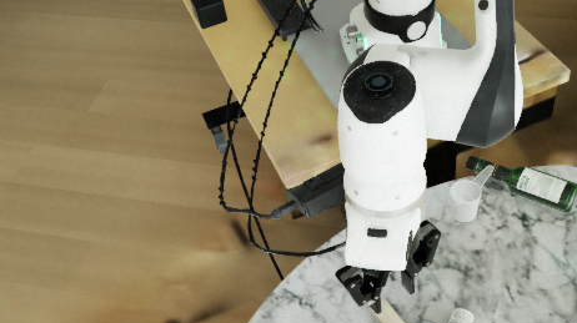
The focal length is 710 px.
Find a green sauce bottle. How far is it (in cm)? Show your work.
Position in the image: (553, 195)
Edges: (521, 196), (531, 167)
Span in pixels = √((531 - 521)² + (196 - 167)²) = 31 px
Physical span ≈ 4.7 cm
Depth = focal length · physical span / span in pixels = 710 · 4.7 / 31 = 107.6 cm
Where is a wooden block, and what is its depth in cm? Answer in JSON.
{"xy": [386, 322], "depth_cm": 97.4}
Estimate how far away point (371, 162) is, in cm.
67.7
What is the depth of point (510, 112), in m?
0.709
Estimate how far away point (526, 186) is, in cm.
107.3
